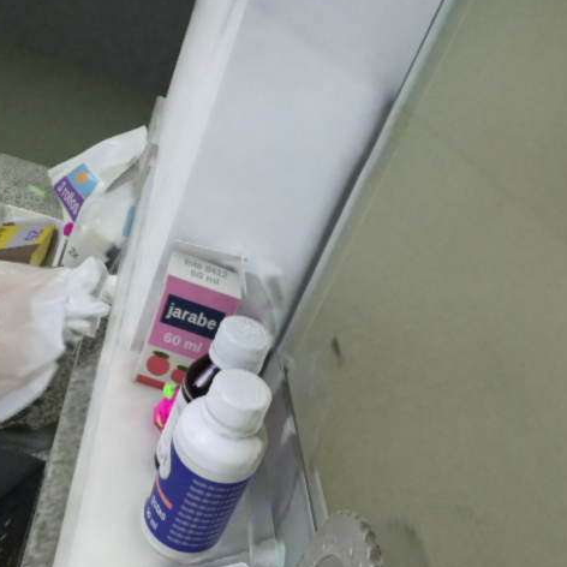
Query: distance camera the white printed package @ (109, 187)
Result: Around 773 mm
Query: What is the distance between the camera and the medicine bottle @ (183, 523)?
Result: Around 329 mm
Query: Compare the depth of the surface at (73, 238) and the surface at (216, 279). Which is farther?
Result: The surface at (73, 238)
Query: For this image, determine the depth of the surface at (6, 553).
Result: Around 486 mm
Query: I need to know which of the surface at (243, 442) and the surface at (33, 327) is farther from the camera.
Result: The surface at (33, 327)
